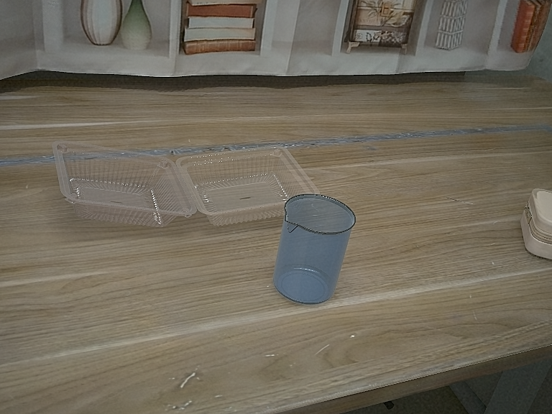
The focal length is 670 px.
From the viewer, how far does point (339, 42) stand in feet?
4.020

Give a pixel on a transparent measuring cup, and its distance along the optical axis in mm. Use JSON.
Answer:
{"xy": [307, 269], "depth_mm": 665}

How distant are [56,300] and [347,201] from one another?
1.343 ft

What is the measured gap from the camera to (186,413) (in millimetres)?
549

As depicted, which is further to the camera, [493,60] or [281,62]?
[493,60]

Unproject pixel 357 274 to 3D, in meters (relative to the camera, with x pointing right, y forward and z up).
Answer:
(0.092, 0.757, -0.076)

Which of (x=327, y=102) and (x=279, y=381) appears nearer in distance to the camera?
(x=279, y=381)

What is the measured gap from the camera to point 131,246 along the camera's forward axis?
2.406 ft

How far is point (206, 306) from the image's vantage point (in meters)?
0.668

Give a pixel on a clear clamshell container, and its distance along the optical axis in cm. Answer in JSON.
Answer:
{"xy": [215, 181], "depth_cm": 87.3}

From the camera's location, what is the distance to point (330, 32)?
1.206 m

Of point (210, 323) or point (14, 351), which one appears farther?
point (210, 323)

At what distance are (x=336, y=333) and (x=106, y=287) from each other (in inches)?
9.20

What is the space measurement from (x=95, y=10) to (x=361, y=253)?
0.555 m

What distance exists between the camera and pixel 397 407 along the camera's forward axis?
5.833ft

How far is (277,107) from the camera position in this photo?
1135 mm

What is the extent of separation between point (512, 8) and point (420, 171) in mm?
532

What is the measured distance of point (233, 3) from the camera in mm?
1092

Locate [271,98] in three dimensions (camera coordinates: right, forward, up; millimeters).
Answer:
(-8, 1164, 187)
